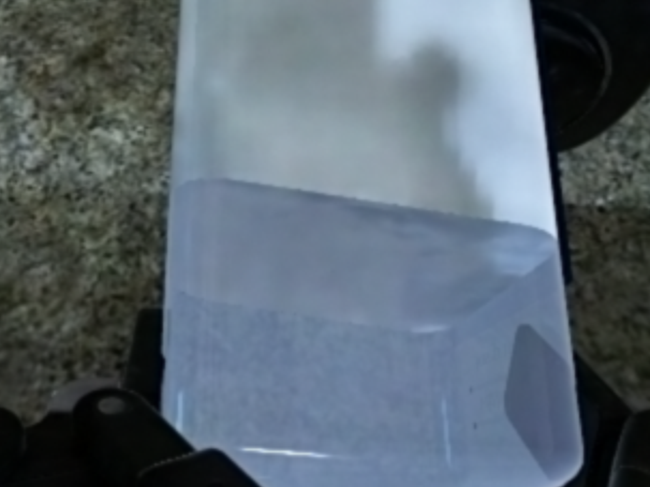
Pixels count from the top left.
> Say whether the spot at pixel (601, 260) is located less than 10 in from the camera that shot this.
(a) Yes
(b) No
b
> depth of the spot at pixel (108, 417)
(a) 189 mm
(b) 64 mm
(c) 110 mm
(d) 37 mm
c
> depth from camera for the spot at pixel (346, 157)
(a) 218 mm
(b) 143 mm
b
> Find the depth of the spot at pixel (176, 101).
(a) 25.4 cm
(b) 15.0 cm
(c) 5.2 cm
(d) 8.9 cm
b
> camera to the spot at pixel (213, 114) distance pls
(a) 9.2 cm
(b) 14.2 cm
b
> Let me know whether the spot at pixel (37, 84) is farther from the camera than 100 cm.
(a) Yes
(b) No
b
